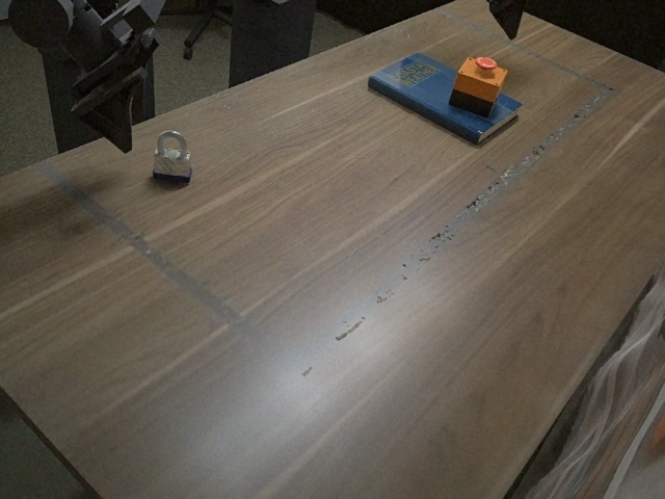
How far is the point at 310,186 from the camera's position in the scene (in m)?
0.93

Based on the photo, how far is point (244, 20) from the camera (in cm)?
148.9

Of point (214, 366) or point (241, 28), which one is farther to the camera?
point (241, 28)

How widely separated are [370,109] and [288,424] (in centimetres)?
65.6

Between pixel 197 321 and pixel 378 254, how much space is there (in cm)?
26.3

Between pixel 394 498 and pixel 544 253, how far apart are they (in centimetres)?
45.6

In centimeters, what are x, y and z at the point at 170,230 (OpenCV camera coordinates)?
(-21.0, -2.5, 81.6)

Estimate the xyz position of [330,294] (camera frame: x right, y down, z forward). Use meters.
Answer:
(-0.002, 0.056, 0.776)

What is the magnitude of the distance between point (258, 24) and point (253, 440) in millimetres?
1116

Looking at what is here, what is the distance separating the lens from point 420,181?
983 mm

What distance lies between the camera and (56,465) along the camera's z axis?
143.4 centimetres

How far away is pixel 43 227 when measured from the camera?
0.78 meters

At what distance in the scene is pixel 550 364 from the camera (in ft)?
2.46

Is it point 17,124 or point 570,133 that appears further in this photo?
point 17,124

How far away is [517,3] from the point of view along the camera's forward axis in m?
1.21

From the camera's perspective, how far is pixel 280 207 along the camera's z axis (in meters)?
0.88

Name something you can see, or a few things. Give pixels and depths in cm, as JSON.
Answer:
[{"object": "padlock", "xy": [173, 160], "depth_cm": 86.2}, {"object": "blue book", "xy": [408, 88], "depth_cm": 114.9}, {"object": "emergency stop button", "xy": [484, 87], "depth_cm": 107.9}]

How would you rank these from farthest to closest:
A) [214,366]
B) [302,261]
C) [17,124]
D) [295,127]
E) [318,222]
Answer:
[17,124] → [295,127] → [318,222] → [302,261] → [214,366]
